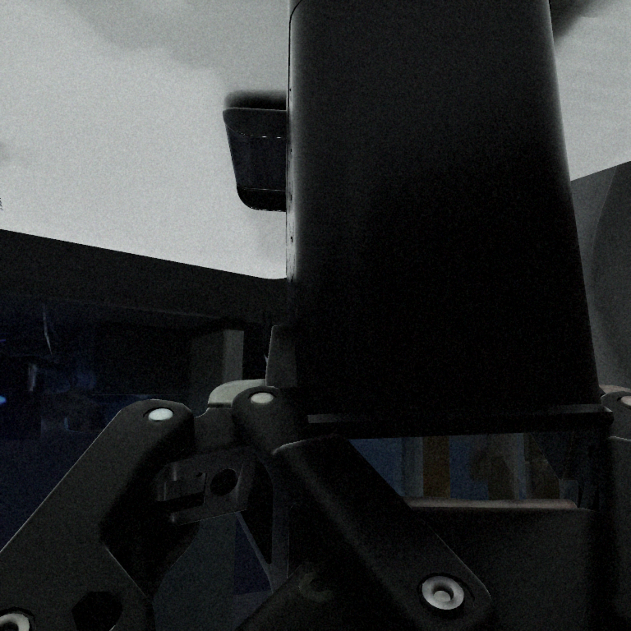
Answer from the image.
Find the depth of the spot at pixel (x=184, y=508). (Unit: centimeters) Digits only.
11.6

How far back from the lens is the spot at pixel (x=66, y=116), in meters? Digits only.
0.234

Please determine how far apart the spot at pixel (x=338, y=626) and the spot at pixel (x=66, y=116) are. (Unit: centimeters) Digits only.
21.6

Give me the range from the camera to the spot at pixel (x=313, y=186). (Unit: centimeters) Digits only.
12.0

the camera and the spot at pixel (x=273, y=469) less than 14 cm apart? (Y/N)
Y

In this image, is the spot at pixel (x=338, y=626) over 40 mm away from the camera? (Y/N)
Y

